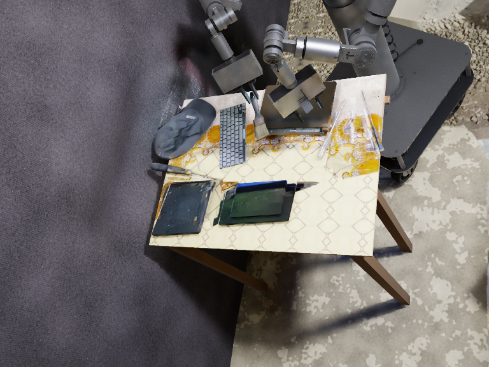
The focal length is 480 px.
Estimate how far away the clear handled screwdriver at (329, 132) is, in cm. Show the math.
Real size ≈ 23.0 cm
Endpoints: (318, 158), (345, 98)
Size in the image = sqrt((345 - 318)^2 + (158 - 98)^2) = 66 px
Distance = focal length * real size / size in the image = 480 * 23.0 / 66 = 167.3 cm
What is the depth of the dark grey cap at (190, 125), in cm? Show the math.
Real size ≈ 29.9 cm
Endpoints: (156, 156), (212, 106)
Size in the image = sqrt((212 - 156)^2 + (156 - 106)^2) = 75 px
Distance = focal length * real size / size in the image = 480 * 29.9 / 75 = 191.4 cm
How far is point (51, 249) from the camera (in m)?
1.469
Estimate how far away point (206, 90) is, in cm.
220.9
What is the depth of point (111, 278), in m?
1.654
